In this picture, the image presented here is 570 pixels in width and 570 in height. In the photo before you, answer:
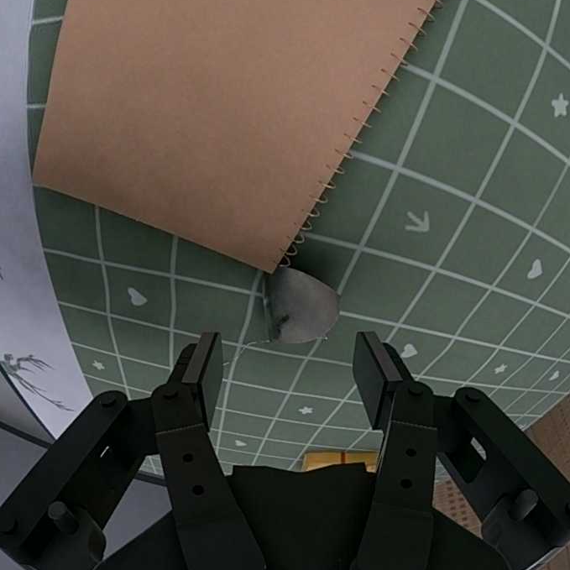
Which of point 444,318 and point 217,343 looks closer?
point 217,343

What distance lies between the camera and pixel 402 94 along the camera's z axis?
117 mm

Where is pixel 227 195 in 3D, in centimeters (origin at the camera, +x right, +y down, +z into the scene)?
(-2.6, -4.0, 14.1)

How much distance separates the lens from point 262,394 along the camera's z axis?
25.8 centimetres

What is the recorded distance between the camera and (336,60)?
103 millimetres

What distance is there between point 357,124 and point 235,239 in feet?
0.255

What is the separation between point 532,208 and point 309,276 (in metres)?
0.134

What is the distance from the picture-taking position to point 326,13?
9.1 centimetres

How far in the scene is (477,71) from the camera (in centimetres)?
10.5

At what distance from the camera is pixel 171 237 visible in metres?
0.167

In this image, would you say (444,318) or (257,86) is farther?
(444,318)

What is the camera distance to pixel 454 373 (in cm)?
23.3

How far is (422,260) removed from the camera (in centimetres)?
17.0

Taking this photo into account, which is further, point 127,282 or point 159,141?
point 127,282

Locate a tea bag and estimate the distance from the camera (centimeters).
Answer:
(303,312), 16.0 centimeters

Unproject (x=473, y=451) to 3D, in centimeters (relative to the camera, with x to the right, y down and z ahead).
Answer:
(6.3, 5.4, 8.6)

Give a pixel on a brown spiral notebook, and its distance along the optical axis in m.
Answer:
(262,82), 0.110 m

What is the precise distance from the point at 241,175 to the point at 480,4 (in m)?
0.135
